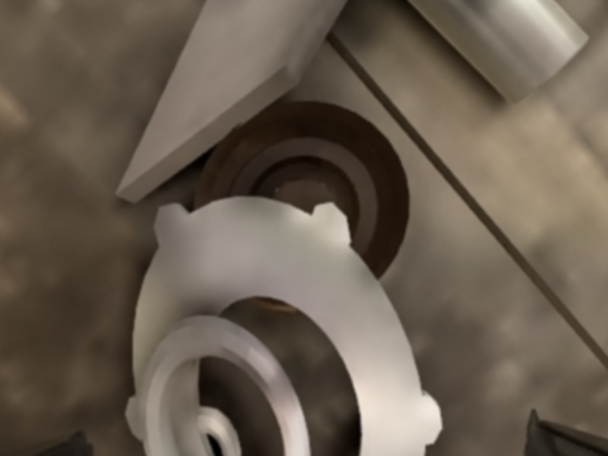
Q: How far is the toothed washer located at (394, 425) away from point (174, 298) in cm? A rough figure will do.
A: approx. 6cm
Q: please estimate depth for the toothed washer located at (394, 425)
[cm] A rough figure will do.
A: approx. 9cm
Q: Find the real distance, not the image one, between point (242, 337) and point (239, 101). [cm] A rough figure will do.
A: approx. 5cm
Q: What's the distance from my viewpoint to point (166, 317) in cm? A rough figure will do.
A: approx. 9cm
Q: Let me know whether point (174, 298) is farther from the camera than 7cm. (yes/no)
A: yes
